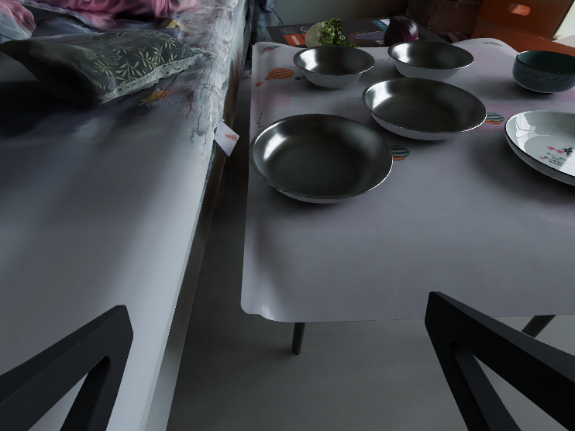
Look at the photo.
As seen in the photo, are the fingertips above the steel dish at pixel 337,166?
No.
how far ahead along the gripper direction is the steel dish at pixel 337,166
Roughly 0.333m.
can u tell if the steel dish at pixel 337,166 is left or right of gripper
Right.
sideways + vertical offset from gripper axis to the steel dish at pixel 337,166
Right by 0.097m, down by 0.062m.
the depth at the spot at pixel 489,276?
Roughly 0.323m.
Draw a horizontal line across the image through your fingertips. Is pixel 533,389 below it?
Yes.
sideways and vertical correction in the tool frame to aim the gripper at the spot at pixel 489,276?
Right by 0.227m, down by 0.131m.
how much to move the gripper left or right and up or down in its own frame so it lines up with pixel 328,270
Right by 0.063m, down by 0.130m.
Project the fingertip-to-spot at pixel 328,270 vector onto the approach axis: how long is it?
Roughly 0.192m.
